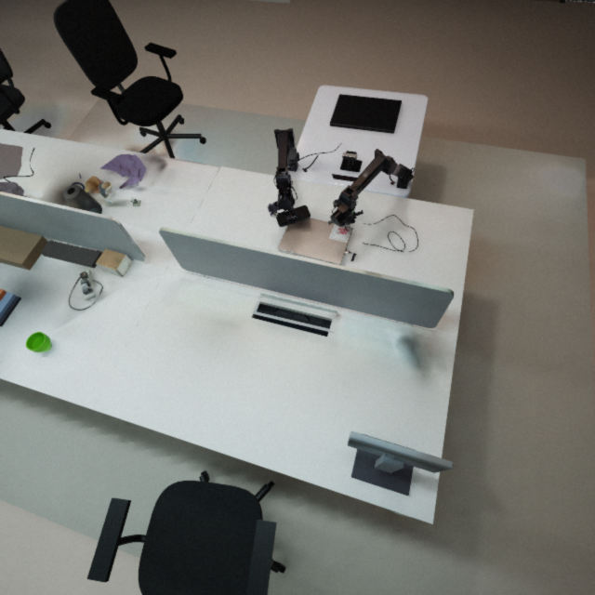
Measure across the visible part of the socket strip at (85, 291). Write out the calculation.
Actual size: about 17.1 cm
Edge pixels: (76, 310), (92, 279)
Size in pixels = sqrt((92 - 76)^2 + (310 - 279)^2) = 35 px
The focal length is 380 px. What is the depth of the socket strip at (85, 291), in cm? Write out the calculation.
Depth = focal length * actual size / size in pixels = 380 * 17.1 / 35 = 185.7 cm
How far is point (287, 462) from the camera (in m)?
1.455
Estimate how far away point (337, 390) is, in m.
1.563
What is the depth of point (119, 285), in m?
1.885
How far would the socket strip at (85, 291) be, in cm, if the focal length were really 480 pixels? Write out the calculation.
Depth = focal length * actual size / size in pixels = 480 * 17.1 / 35 = 234.5 cm
